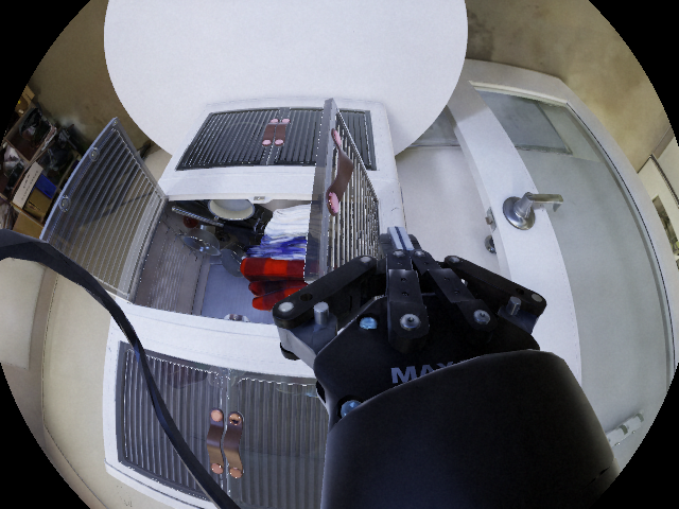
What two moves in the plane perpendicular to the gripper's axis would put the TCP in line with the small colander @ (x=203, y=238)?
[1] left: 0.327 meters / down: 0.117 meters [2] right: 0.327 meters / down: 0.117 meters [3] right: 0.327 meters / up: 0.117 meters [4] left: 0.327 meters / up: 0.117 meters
[1] left: 0.327 meters / down: 0.117 meters
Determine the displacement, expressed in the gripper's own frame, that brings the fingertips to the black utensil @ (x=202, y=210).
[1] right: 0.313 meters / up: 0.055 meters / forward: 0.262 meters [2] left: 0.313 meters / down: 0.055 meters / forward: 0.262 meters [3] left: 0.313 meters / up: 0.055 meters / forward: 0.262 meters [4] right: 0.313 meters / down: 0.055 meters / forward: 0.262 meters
[2] left: 0.313 meters / down: 0.055 meters / forward: 0.262 meters
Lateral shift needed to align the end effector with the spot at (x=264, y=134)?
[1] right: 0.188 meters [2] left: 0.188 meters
[2] left: 0.188 meters
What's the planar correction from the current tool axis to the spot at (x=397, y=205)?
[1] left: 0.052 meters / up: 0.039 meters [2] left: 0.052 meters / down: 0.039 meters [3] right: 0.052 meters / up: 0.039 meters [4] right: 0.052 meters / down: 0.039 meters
[4] right: 0.052 meters / down: 0.039 meters
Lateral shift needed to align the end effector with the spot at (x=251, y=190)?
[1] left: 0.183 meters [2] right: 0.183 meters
[1] left: 0.183 meters
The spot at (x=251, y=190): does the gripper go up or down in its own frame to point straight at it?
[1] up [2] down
[2] down
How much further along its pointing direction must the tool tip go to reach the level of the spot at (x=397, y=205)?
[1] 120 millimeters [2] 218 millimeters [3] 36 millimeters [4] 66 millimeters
[2] 218 millimeters
